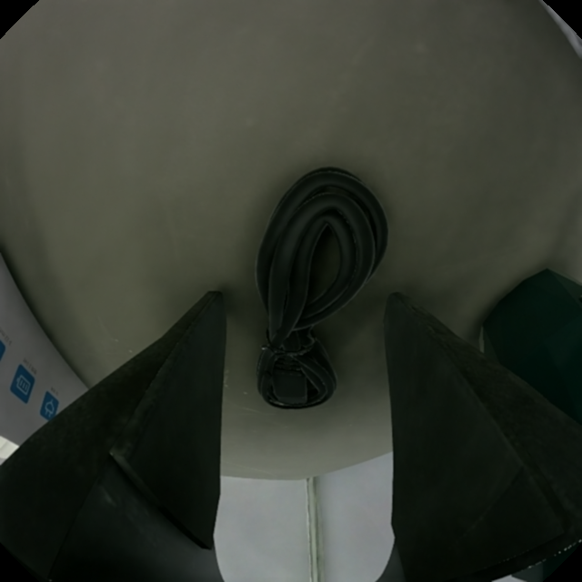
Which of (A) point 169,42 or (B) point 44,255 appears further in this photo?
(B) point 44,255

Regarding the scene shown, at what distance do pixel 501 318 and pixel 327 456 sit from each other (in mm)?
278

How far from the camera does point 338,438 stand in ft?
0.70

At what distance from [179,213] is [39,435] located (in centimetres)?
5.8

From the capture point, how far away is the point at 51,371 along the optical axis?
10.0cm

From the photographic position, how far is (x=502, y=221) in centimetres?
6.2

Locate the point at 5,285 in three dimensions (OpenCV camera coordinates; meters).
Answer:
(-0.119, -0.002, 0.064)

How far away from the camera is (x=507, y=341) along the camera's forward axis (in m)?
0.07

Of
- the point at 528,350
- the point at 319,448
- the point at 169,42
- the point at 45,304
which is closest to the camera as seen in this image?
the point at 169,42

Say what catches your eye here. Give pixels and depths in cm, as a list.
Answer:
- black coiled cable (276,285): 5.4 cm

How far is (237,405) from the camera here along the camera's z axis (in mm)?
147

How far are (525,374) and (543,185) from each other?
0.204 feet

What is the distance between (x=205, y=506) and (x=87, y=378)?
0.474ft

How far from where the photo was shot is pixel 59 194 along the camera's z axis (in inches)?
2.04

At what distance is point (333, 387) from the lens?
10.7 centimetres

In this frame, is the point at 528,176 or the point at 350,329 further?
the point at 350,329

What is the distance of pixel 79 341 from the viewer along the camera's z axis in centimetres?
10.3

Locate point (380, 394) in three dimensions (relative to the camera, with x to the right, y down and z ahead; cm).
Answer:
(5.3, 6.1, 14.2)
